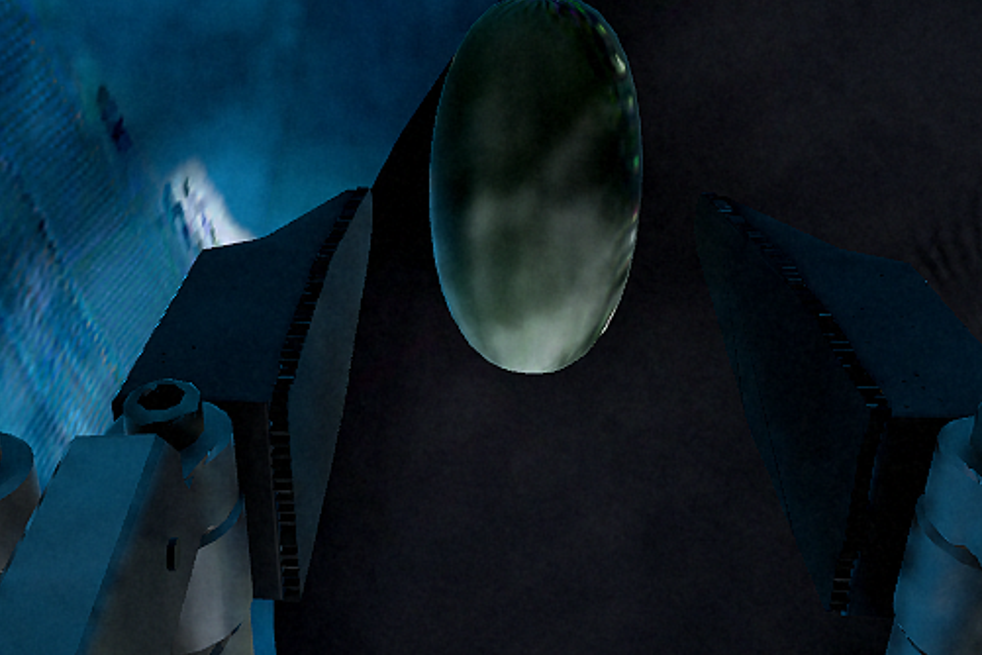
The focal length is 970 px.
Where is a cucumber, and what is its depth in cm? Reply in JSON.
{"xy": [514, 224], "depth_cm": 12.5}
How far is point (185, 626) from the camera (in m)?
0.069
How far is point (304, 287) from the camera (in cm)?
9.1
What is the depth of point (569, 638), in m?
0.157
